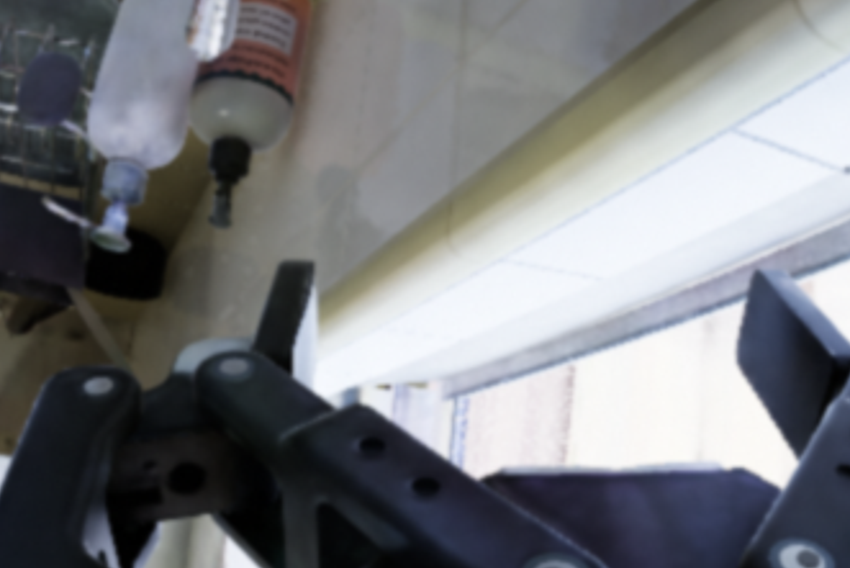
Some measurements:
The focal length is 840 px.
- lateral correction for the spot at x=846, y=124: right
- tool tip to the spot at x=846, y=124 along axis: 0.7in
